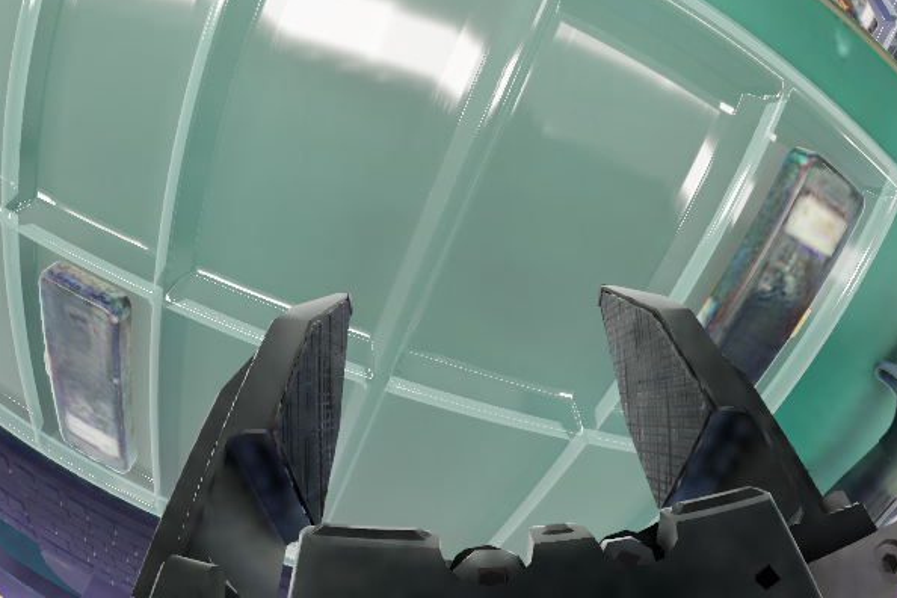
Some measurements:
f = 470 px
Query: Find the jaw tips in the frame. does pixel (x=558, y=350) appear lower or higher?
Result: Lower
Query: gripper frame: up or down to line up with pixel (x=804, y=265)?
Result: Down
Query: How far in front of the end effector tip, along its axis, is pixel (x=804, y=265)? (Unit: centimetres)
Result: Around 3.5 centimetres
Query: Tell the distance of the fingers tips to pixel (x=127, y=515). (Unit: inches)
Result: Around 11.7 inches
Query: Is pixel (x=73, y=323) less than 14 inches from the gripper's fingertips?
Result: Yes
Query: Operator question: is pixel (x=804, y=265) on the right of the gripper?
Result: Yes
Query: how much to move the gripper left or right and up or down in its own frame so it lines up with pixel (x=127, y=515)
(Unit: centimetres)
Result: 21.7 centimetres to the left; 20.0 centimetres down
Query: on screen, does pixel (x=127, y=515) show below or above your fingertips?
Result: Below
